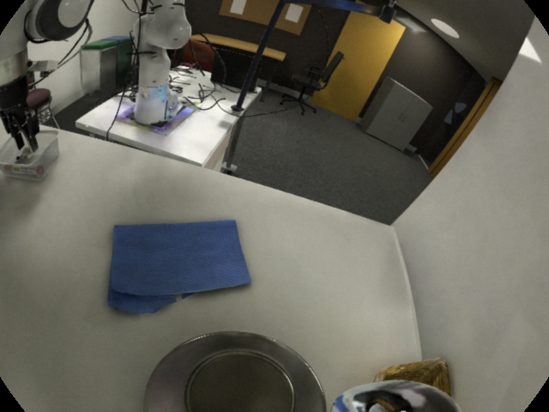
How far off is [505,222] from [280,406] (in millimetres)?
400

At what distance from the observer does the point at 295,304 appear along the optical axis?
0.296 metres

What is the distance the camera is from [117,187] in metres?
0.321

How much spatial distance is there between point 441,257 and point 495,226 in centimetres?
12.3

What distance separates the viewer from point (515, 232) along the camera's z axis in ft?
0.602

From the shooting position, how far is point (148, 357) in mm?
187

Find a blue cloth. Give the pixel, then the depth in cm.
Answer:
(171,270), 26.6 cm

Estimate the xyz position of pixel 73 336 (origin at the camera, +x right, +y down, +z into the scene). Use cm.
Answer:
(-24.5, 15.9, 15.7)

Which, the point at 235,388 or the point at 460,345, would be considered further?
the point at 460,345

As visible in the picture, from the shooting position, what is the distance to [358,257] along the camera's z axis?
0.394 metres

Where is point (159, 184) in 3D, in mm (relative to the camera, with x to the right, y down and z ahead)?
(-203, -37, 358)

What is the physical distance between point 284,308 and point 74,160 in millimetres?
486

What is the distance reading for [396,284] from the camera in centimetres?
37.5

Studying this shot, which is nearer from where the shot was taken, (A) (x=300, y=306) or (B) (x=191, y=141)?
(A) (x=300, y=306)

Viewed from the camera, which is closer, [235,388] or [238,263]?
[235,388]

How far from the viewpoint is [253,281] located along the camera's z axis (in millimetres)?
301

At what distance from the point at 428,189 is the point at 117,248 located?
0.578 metres

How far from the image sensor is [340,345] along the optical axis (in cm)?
26.8
